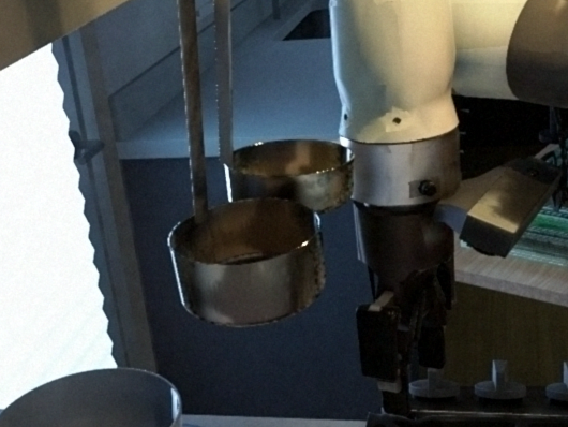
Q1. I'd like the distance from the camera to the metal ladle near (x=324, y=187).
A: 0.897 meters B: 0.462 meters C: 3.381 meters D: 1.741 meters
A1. B

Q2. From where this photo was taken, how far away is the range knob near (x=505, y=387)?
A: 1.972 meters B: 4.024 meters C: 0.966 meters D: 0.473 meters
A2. C

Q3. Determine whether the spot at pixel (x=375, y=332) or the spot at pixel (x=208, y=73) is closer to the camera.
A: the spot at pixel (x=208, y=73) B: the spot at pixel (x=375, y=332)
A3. B

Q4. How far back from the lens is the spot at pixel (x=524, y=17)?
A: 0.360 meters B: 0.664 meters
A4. B

